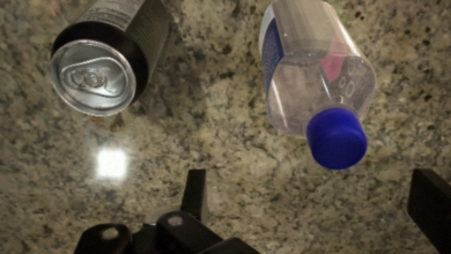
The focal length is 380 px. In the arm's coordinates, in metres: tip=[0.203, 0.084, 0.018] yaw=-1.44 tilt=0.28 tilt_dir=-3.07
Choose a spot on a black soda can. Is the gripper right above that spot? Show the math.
Black soda can: pixel (113, 43)
Going straight down, the gripper lands at: (284, 96)
Error right in the picture ~ -0.106 m
Error up in the picture ~ 0.026 m
Picture right, in the arm's axes = (cos(yaw), sin(yaw)) = (cos(-1.44), sin(-1.44)) = (0.130, -0.991)
Picture up, in the arm's axes = (-sin(yaw), cos(yaw)) = (0.991, 0.130)
Move = error right * picture right + error up * picture up = -0.106 * (0.130, -0.991) + 0.026 * (0.991, 0.130) = (0.012, 0.108) m
Goal = tip + move = (0.203, 0.084) + (0.012, 0.108) = (0.215, 0.192) m
Distance to move = sqrt(0.012**2 + 0.108**2) = 0.109 m
Lined up (within 0.02 m)? 0.109 >= 0.02, so no
